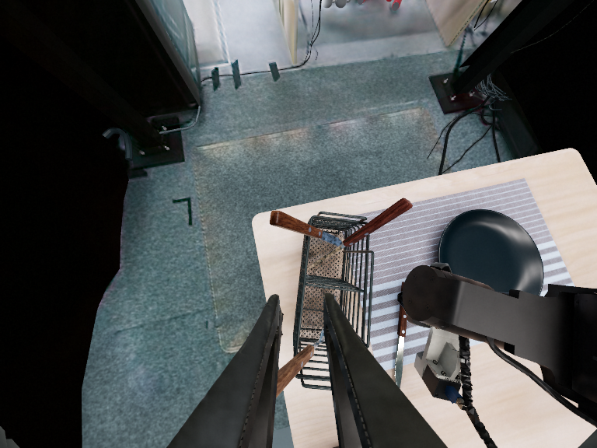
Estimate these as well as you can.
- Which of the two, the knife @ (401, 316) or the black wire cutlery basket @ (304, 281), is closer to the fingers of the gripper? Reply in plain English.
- closer: the black wire cutlery basket
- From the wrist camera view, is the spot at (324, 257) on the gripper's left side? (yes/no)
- no
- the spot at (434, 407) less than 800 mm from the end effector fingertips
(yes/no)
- yes
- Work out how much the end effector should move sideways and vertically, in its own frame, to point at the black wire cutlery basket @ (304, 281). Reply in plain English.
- Go 6 mm right and 96 mm down.
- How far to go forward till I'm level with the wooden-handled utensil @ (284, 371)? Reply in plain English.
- 16 mm or so.
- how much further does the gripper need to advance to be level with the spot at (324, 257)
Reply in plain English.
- 160 mm ahead.
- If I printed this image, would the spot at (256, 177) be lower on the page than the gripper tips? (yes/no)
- No.
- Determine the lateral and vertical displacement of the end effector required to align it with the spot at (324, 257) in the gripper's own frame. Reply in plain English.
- You'd move 41 mm right and 107 mm down.
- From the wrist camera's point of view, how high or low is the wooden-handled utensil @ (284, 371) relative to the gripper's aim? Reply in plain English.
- 130 mm down relative to the gripper axis.
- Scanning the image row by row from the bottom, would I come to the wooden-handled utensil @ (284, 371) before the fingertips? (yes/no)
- Yes.
